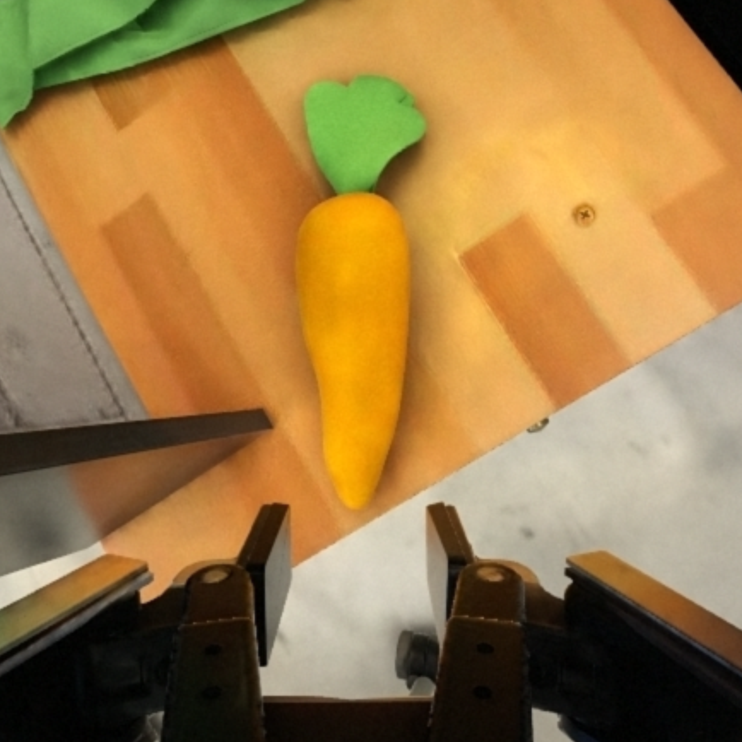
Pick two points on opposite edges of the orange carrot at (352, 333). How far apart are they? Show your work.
Real span ≈ 15.6 cm
Opposite edges: (343, 502), (367, 75)
Apparent span = √((367 - 343)² + (502 - 75)²) = 428 px
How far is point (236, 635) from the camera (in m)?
0.088
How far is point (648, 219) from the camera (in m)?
0.210
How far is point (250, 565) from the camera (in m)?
0.123
